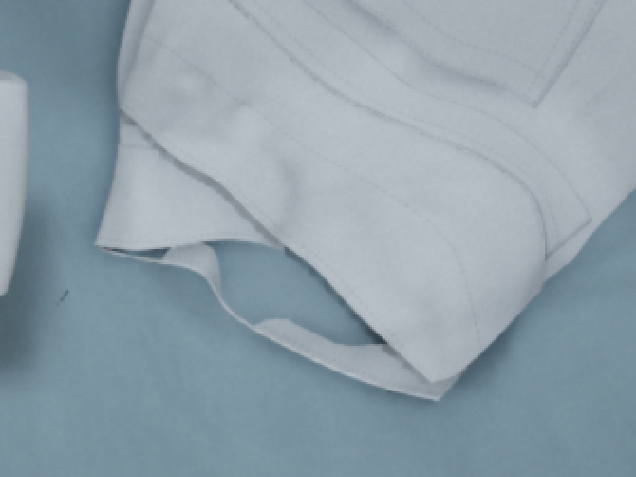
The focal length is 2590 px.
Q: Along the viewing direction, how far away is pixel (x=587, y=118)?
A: Estimated at 1093 millimetres.
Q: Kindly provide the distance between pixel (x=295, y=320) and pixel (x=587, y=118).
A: That's roughly 153 millimetres.
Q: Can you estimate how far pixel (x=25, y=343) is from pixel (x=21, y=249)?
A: Looks like 41 millimetres.
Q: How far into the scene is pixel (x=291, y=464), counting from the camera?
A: Maybe 1118 millimetres.
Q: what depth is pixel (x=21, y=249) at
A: Maybe 1128 millimetres.
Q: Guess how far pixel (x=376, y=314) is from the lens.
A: Estimated at 1076 millimetres.
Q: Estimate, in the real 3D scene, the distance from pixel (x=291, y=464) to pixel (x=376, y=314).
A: Best guess: 86 millimetres.
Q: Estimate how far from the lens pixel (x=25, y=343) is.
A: Maybe 1130 millimetres.
